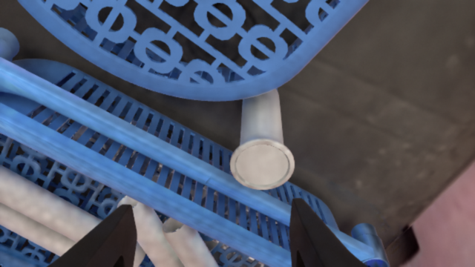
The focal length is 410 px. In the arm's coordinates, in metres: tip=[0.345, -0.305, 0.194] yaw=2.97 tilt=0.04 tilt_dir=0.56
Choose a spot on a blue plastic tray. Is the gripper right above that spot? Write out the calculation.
Blue plastic tray: pixel (197, 87)
Spot straight below the gripper: (233, 29)
Offset right in the picture: about -0.015 m
Offset up in the picture: about -0.008 m
Picture right, in the arm's axes = (cos(yaw), sin(yaw)) = (cos(2.97), sin(2.97)) = (-0.985, 0.171)
Picture up, in the arm's axes = (-sin(yaw), cos(yaw)) = (-0.171, -0.985)
Move = offset right * picture right + offset up * picture up = -0.015 * (-0.985, 0.171) + (-0.008) * (-0.171, -0.985) = (0.016, 0.005) m
New position = tip + move = (0.345, -0.305) + (0.016, 0.005) = (0.361, -0.300) m
Length of the move = sqrt(0.016^2 + 0.005^2) = 0.017 m
Lined up (within 0.02 m)? 0.017 < 0.02, so yes
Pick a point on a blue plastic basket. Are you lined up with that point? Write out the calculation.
Blue plastic basket: pixel (41, 82)
Spot straight below the gripper: (233, 29)
Offset right in the picture: about -0.096 m
Offset up in the picture: about -0.009 m
Picture right, in the arm's axes = (cos(yaw), sin(yaw)) = (cos(2.97), sin(2.97)) = (-0.985, 0.171)
Picture up, in the arm's axes = (-sin(yaw), cos(yaw)) = (-0.171, -0.985)
Move = offset right * picture right + offset up * picture up = -0.096 * (-0.985, 0.171) + (-0.009) * (-0.171, -0.985) = (0.096, -0.008) m
New position = tip + move = (0.345, -0.305) + (0.096, -0.008) = (0.441, -0.313) m
Length of the move = sqrt(0.096^2 + (-0.008)^2) = 0.096 m
Lined up (within 0.02 m)? 0.096 >= 0.02, so no
